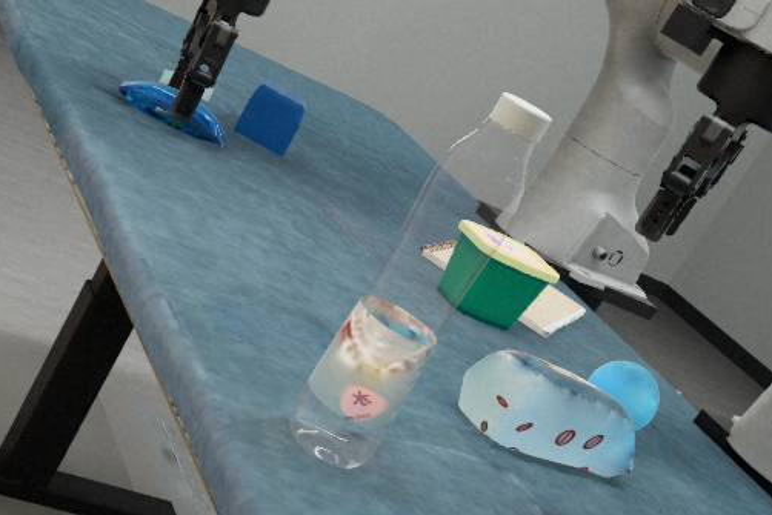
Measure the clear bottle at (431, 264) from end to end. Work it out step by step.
Real size ~ 23.1 cm
Edges: (318, 457), (528, 103)
Size in the image = sqrt((528 - 318)**2 + (457 - 103)**2) = 412 px
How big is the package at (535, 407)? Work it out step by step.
Real size ~ 14.6 cm
Edges: (463, 379), (635, 447)
Size in the image = sqrt((635 - 463)**2 + (447 - 379)**2) = 185 px
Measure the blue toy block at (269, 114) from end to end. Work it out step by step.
Real size ~ 6.3 cm
Edges: (247, 103), (298, 130)
Size in the image = sqrt((298 - 247)**2 + (130 - 103)**2) = 58 px
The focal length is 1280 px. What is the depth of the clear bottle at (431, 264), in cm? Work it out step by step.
Depth = focal length * real size / size in the image = 1280 * 23.1 / 412 = 71.8 cm
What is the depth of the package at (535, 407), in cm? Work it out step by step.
Depth = focal length * real size / size in the image = 1280 * 14.6 / 185 = 101.0 cm
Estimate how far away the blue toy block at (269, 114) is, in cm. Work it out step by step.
Depth = focal length * real size / size in the image = 1280 * 6.3 / 58 = 139.0 cm
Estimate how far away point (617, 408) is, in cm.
96.3
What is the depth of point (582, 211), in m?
1.57
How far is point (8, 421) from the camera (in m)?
2.17
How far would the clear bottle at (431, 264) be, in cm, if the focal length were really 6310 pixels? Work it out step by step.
Depth = focal length * real size / size in the image = 6310 * 23.1 / 412 = 353.8 cm
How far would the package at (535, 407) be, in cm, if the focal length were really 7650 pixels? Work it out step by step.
Depth = focal length * real size / size in the image = 7650 * 14.6 / 185 = 603.7 cm
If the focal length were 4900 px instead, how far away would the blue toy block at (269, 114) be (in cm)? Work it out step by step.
Depth = focal length * real size / size in the image = 4900 * 6.3 / 58 = 532.2 cm
